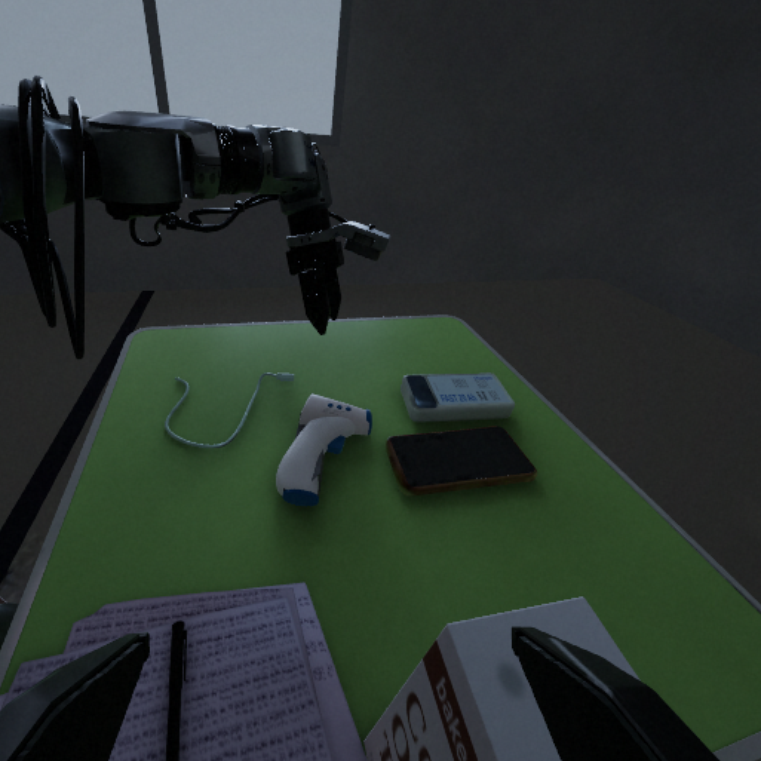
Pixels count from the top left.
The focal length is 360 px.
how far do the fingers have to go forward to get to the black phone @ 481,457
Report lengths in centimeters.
35 centimeters
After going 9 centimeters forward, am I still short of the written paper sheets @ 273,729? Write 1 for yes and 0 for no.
1
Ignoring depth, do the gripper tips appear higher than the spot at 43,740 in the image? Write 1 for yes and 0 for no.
1
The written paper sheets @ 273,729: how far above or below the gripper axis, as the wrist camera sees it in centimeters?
18 centimeters down
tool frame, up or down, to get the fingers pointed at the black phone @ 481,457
down
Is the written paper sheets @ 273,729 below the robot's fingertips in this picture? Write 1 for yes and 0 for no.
1
